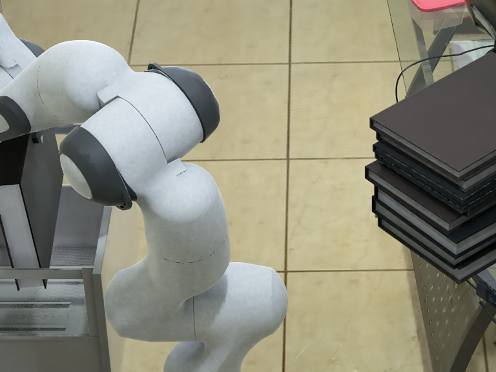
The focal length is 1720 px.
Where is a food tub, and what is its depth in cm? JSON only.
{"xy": [451, 18], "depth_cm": 362.1}
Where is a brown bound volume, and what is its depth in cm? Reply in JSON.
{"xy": [482, 99], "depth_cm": 300.0}
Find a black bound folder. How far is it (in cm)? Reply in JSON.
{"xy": [459, 198], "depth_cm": 288.1}
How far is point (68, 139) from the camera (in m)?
2.153
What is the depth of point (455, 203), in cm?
287.9
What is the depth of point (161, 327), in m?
2.379
